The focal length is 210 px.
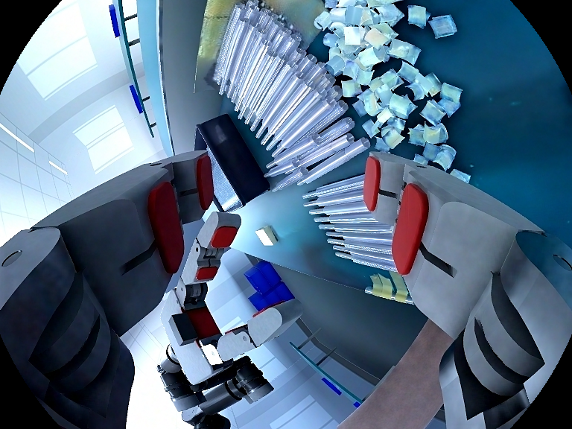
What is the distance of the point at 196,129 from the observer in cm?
33.8

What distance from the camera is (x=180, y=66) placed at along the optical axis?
42.2cm

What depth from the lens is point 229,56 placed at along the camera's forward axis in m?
0.19

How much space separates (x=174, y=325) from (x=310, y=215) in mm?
254

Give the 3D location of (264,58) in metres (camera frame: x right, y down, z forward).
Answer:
(-0.020, -0.148, 0.165)

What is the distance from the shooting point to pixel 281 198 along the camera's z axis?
0.37 m

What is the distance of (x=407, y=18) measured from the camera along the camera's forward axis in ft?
0.26

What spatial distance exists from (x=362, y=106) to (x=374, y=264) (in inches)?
6.99

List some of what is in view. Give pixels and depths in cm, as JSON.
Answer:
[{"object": "translucent tube", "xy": [324, 105], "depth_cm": 15.6}, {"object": "curved plastic scrap", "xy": [392, 14], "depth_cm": 7.8}, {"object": "clear tube", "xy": [359, 229], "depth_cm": 23.0}]

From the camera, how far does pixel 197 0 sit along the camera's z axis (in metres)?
0.21

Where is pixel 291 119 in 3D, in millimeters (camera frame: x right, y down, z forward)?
(6, -94, 197)

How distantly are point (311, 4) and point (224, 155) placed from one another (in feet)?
0.88

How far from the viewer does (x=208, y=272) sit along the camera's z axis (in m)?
0.26

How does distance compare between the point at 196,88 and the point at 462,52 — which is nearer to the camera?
the point at 462,52

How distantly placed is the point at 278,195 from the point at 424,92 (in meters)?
0.29

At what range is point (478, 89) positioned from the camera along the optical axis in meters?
0.07

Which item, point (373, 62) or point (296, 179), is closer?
point (373, 62)

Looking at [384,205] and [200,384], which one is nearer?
[384,205]
